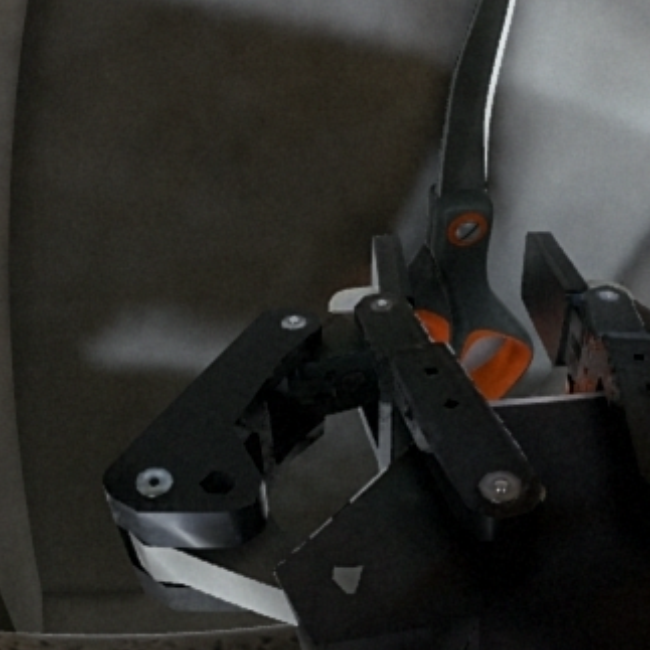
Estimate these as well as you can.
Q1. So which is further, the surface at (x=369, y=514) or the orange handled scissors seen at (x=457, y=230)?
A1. The orange handled scissors seen at (x=457, y=230).

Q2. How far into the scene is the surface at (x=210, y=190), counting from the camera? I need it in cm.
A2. 15.6 cm.

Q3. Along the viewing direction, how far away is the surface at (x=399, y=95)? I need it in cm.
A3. 14.8 cm.

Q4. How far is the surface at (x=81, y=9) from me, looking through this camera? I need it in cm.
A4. 11.1 cm.

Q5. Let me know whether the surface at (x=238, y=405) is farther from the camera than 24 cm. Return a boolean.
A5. False

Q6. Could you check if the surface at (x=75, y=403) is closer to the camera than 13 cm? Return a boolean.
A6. False

